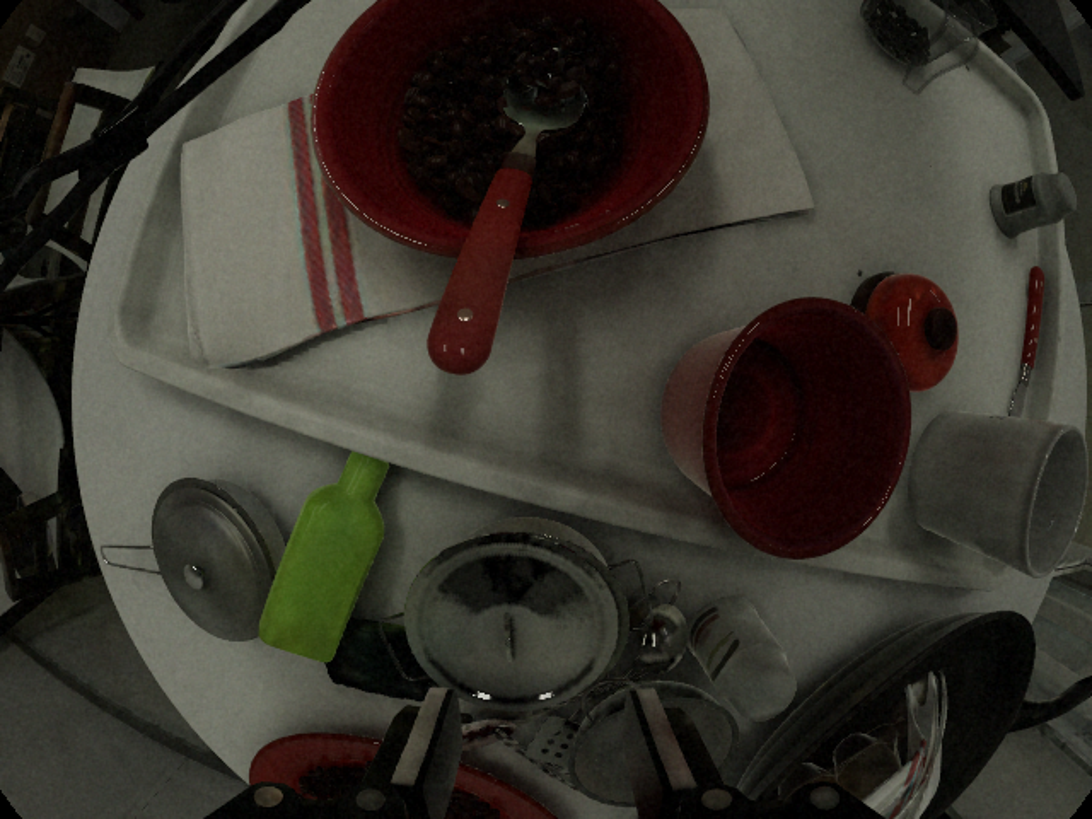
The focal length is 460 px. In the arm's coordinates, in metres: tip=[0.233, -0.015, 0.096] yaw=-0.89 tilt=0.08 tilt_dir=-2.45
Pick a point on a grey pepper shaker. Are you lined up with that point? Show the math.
Grey pepper shaker: pixel (1014, 219)
Spot straight below the gripper: (543, 576)
Error right in the image ≈ 0.342 m
Error up in the image ≈ 0.212 m
Image right, in the arm's axes = (cos(yaw), sin(yaw)) = (cos(-0.89), sin(-0.89)) = (0.629, -0.777)
Image up, in the arm's axes = (-sin(yaw), cos(yaw)) = (0.777, 0.629)
Move = error right · image right + error up · image up = 0.342 · (0.629, -0.777) + 0.212 · (0.777, 0.629) = (0.380, -0.132) m
Goal = tip + move = (0.233, -0.015) + (0.380, -0.132) = (0.613, -0.147) m
Length of the move = √(0.380² + (-0.132)²) = 0.402 m
Lined up (within 0.02 m)? 0.402 ≥ 0.02, so no
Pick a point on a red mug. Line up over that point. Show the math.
Red mug: pixel (799, 406)
Spot straight below the gripper: (543, 576)
Error right in the image ≈ 0.132 m
Error up in the image ≈ 0.072 m
Image right, in the arm's axes = (cos(yaw), sin(yaw)) = (cos(-0.89), sin(-0.89)) = (0.629, -0.777)
Image up, in the arm's axes = (-sin(yaw), cos(yaw)) = (0.777, 0.629)
Move = error right · image right + error up · image up = 0.132 · (0.629, -0.777) + 0.072 · (0.777, 0.629) = (0.139, -0.057) m
Goal = tip + move = (0.233, -0.015) + (0.139, -0.057) = (0.372, -0.072) m
Length of the move = √(0.139² + (-0.057)²) = 0.150 m
Lined up already (within 0.02 m)? 0.150 ≥ 0.02, so no
